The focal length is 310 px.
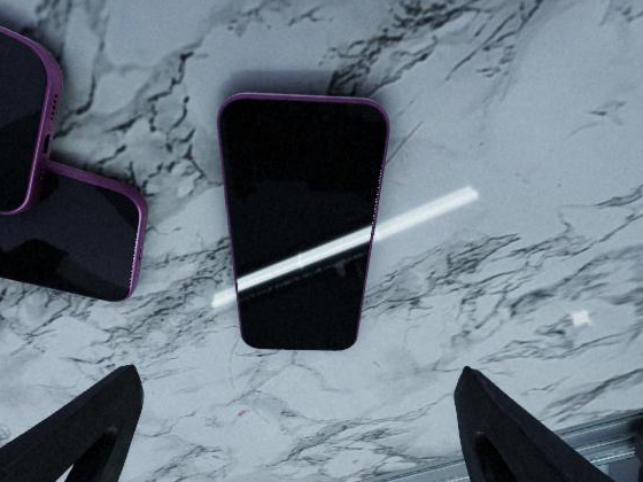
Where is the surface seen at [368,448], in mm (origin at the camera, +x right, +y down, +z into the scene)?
(40, 179, 275)

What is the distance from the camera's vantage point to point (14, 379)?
0.695ft

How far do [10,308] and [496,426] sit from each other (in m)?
0.248

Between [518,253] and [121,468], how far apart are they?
7.71 inches

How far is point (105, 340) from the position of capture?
0.645 ft

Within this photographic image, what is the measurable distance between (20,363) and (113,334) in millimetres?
73

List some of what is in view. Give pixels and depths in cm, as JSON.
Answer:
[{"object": "black phone", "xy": [317, 218], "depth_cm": 14.7}]

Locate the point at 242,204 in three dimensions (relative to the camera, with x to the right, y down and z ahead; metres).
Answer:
(-0.037, -0.017, 0.142)

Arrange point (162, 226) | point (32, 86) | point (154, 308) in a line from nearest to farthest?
point (32, 86)
point (162, 226)
point (154, 308)

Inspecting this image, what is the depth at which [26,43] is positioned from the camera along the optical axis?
10.8cm

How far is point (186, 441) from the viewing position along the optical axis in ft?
0.849

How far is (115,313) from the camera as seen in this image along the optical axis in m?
0.186

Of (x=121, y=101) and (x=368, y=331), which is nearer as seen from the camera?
(x=121, y=101)

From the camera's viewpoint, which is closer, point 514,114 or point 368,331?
point 514,114

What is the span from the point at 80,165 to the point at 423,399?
266 millimetres

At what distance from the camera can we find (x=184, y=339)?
0.653 ft

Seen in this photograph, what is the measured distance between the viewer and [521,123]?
140 mm

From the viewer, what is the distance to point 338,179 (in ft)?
0.449
